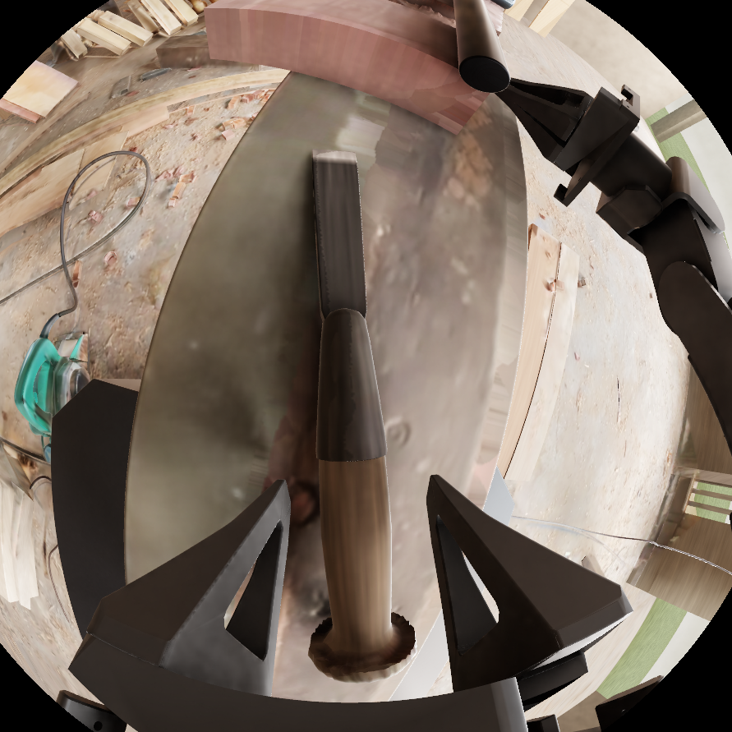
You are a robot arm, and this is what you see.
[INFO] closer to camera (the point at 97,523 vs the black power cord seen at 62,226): point at 97,523
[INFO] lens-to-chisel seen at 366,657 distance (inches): 3.2
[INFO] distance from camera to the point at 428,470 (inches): 5.2
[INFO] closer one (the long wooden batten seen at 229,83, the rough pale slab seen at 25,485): rough pale slab
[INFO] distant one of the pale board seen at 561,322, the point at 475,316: pale board seen at 561,322
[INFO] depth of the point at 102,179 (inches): 14.9
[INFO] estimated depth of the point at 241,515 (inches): 2.8
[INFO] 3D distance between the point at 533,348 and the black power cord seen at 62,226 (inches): 40.2
